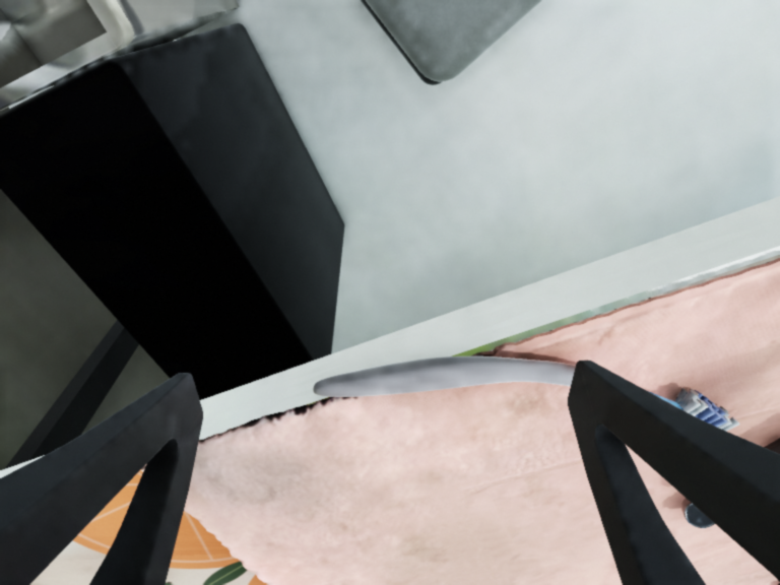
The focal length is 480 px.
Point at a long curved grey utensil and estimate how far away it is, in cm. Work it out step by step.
Location: (433, 379)
Endpoints: (443, 356), (444, 388)
Size in pixels = √((444 - 443)² + (388 - 356)²) = 32 px
Physical size ≈ 1.3 cm
Depth = focal length · physical size / size in pixels = 480 · 1.3 / 32 = 19.5 cm
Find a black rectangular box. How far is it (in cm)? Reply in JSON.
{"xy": [194, 141], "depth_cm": 47.4}
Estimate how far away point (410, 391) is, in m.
0.199
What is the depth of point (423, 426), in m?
0.233
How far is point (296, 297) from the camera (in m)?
0.586
